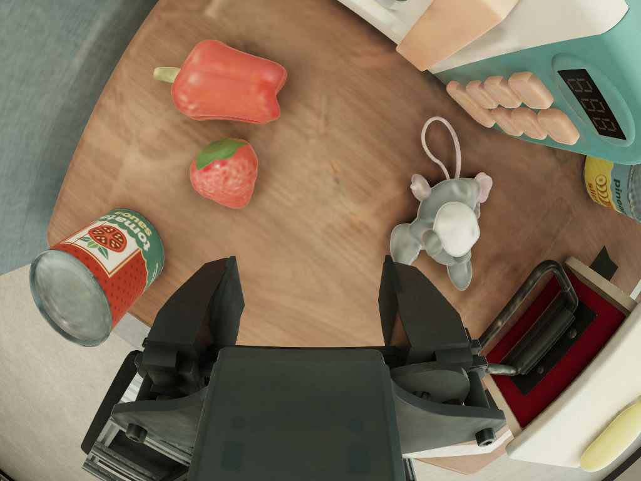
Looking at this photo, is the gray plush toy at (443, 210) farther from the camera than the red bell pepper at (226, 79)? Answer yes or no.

yes

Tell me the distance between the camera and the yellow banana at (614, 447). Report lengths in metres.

around 0.16 metres

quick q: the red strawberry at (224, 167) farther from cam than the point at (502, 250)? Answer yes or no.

no

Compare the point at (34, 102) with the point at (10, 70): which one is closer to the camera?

the point at (10, 70)

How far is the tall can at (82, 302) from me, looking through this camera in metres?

around 0.15 metres

